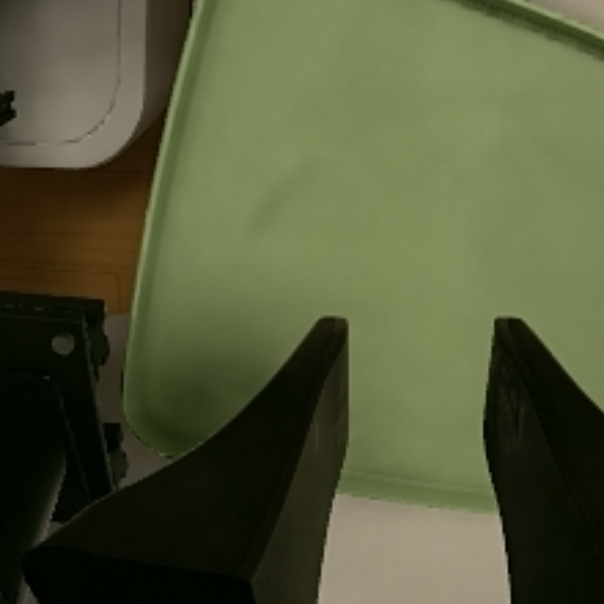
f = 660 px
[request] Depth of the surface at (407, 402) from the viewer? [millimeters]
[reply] approximately 333 mm
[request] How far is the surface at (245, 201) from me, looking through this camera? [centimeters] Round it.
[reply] approximately 28 cm
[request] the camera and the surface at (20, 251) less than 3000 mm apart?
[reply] yes
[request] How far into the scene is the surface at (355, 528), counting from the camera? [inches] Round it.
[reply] approximately 15 in
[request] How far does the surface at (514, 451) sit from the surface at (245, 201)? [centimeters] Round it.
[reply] approximately 21 cm
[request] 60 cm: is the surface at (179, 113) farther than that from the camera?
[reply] no
